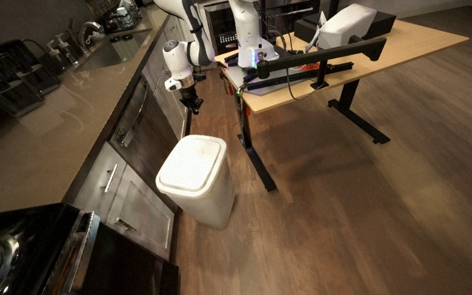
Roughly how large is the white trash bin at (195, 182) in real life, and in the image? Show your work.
Real size ≈ 49.9 cm
Edges: (188, 214), (208, 135)
Size in the image = sqrt((208 - 188)^2 + (214 - 135)^2) = 81 px
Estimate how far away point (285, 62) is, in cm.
51.1
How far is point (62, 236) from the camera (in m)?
0.52
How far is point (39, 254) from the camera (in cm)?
46.2
